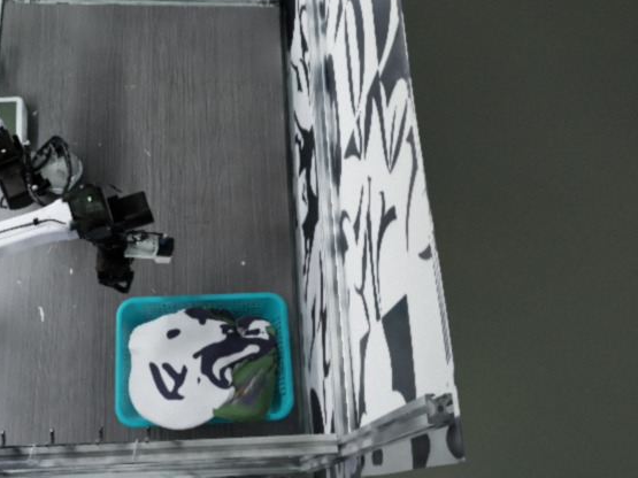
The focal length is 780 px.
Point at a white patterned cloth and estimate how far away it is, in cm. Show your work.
Position in the image: (174, 364)
Edge pixels: (200, 307), (200, 424)
Span in the image = 424 - 307 = 117 px
Actual span ≈ 24.6 cm
Distance from the camera = focal length × actual span / span in the image = 780 × 24.6 / 117 = 164.0 cm
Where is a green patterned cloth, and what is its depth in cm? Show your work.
Position in the image: (247, 394)
Edge pixels: (235, 367), (273, 387)
Span in the image = √((273 - 235)² + (387 - 367)²) = 43 px
Actual span ≈ 9.2 cm
Distance from the camera = focal length × actual span / span in the image = 780 × 9.2 / 43 = 166.9 cm
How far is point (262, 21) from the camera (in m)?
2.05
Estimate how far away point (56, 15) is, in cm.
200.8
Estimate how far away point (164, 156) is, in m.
1.89
